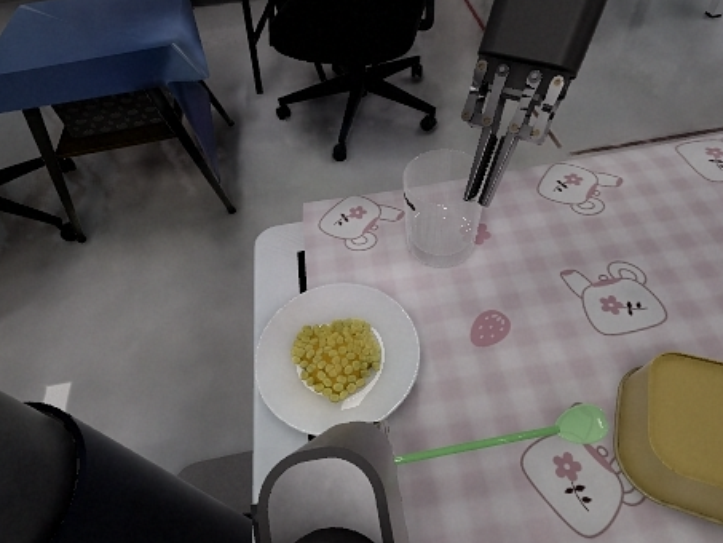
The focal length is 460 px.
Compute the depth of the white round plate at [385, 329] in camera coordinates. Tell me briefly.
Roughly 1.5 feet from the viewpoint.
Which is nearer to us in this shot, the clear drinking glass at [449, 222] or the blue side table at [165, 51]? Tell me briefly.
Looks like the clear drinking glass.
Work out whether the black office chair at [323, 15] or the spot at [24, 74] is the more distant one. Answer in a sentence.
The farther one is the black office chair at [323, 15].
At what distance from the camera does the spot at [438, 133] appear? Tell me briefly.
6.1 feet, roughly.
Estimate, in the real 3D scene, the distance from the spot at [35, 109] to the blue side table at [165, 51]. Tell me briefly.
Best guess: 1.5 feet.
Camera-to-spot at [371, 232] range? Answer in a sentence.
I'd estimate 1.8 feet.
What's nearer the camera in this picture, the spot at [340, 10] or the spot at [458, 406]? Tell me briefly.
Looks like the spot at [458, 406].
